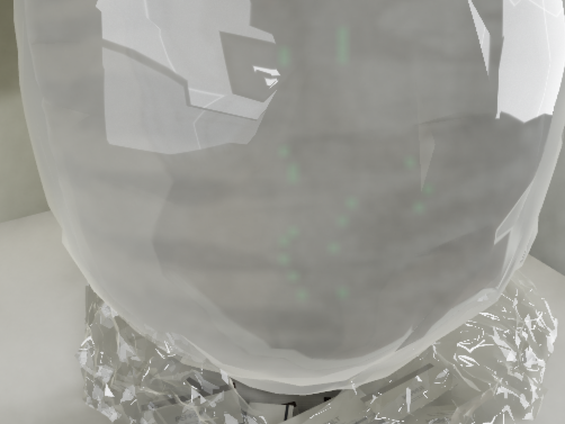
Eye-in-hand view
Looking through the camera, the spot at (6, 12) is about 23 centimetres away.
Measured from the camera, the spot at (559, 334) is 18 centimetres away.
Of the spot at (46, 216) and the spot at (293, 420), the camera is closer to the spot at (293, 420).
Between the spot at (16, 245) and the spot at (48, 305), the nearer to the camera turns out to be the spot at (48, 305).
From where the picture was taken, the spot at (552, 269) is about 22 centimetres away.
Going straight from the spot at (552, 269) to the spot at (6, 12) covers 38 centimetres.
